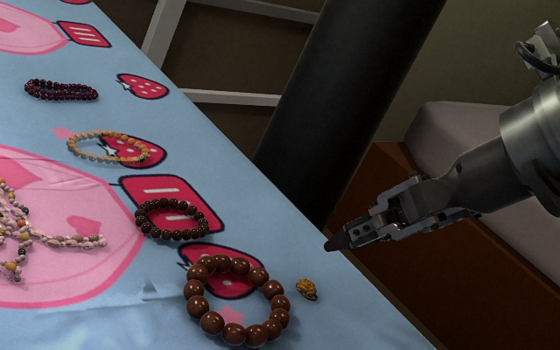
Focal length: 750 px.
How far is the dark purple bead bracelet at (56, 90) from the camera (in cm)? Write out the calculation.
Real size ≈ 7.9 cm
Opposite edges: (24, 86), (97, 96)
Size in pixels = √((97 − 24)² + (96 − 86)²) = 74 px
Depth = focal length × real size ÷ size in pixels = 750 × 7.9 ÷ 74 = 80.1 cm
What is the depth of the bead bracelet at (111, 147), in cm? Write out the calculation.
Real size ≈ 8.0 cm
Opposite edges: (67, 140), (149, 153)
Size in pixels = √((149 − 67)² + (153 − 140)²) = 83 px
Depth = focal length × real size ÷ size in pixels = 750 × 8.0 ÷ 83 = 72.3 cm
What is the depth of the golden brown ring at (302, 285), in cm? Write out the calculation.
Real size ≈ 2.4 cm
Opposite edges: (298, 280), (317, 299)
Size in pixels = √((317 − 298)² + (299 − 280)²) = 27 px
Depth = focal length × real size ÷ size in pixels = 750 × 2.4 ÷ 27 = 66.7 cm
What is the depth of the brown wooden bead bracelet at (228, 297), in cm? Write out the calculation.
Real size ≈ 8.9 cm
Opposite edges: (186, 276), (286, 326)
Size in pixels = √((286 − 186)² + (326 − 276)²) = 112 px
Depth = focal length × real size ÷ size in pixels = 750 × 8.9 ÷ 112 = 59.6 cm
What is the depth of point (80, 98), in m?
0.794
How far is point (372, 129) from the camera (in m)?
0.934
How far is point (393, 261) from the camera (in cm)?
213.4
